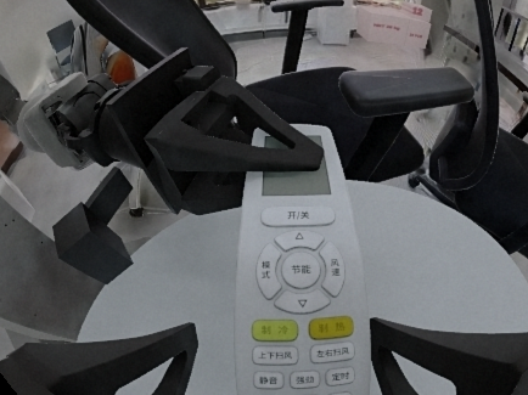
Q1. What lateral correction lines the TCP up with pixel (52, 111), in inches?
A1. Roughly 8.5 in to the left for pixel (52, 111).

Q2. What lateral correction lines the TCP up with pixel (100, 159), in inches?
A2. Roughly 5.5 in to the left for pixel (100, 159).

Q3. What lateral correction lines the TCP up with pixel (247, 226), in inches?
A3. Roughly 0.6 in to the left for pixel (247, 226).

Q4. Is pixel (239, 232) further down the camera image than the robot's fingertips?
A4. No.

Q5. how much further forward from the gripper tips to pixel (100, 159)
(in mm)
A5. 60 mm along the approach axis.

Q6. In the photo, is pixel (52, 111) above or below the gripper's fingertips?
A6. In the photo, pixel (52, 111) is above the gripper's fingertips.

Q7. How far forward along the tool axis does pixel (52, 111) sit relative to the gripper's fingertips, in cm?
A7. 5.7 cm from the fingertips.

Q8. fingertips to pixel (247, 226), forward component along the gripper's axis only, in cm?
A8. Close to 1.1 cm.

